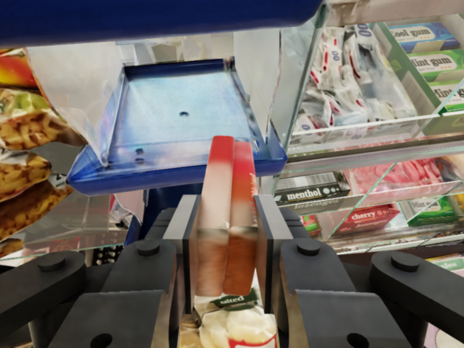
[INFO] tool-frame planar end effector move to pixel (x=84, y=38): Left by 2.6 inches, up by 2.8 inches.
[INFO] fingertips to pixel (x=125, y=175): 4.7 inches.
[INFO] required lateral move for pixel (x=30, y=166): Left.
